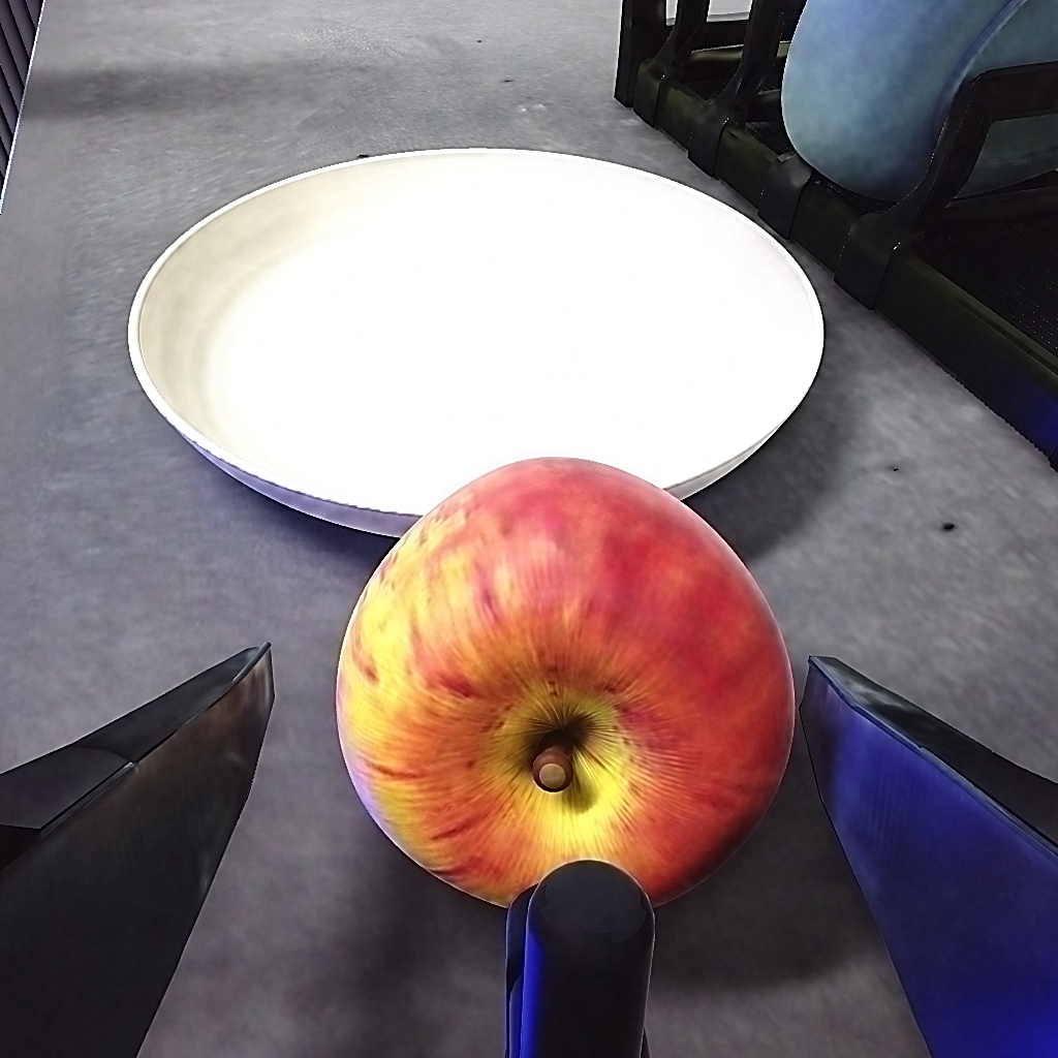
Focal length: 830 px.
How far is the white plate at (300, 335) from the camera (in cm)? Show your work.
Actual span ~ 19.7 cm
Edge pixels: (139, 380), (814, 290)
Span in pixels = sqrt((814 - 139)**2 + (380 - 290)**2) = 681 px
Distance = focal length * actual span / span in pixels = 830 * 19.7 / 681 = 24.0 cm
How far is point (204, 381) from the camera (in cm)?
24.0
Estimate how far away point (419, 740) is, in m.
0.109
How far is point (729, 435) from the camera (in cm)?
23.0
